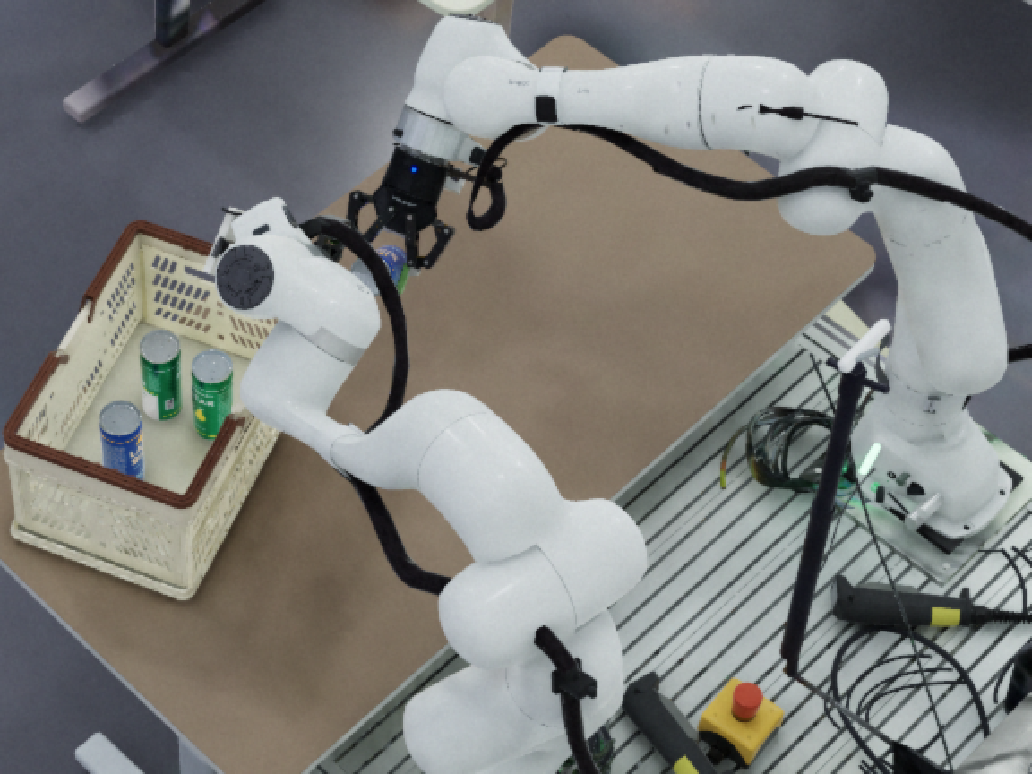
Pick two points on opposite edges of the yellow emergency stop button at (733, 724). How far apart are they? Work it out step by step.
Real span ≈ 8.7 cm
Edge pixels: (709, 704), (763, 749)
Span in the image = √((763 − 709)² + (749 − 704)²) = 70 px
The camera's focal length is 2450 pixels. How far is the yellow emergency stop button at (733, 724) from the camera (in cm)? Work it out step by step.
Depth = focal length × real span / span in the image = 2450 × 8.7 / 70 = 304.5 cm
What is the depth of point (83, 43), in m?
4.837
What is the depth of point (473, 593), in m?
2.394
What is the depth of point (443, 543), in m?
3.119
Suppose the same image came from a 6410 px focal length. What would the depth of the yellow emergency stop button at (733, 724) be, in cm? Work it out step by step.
Depth = focal length × real span / span in the image = 6410 × 8.7 / 70 = 796.7 cm
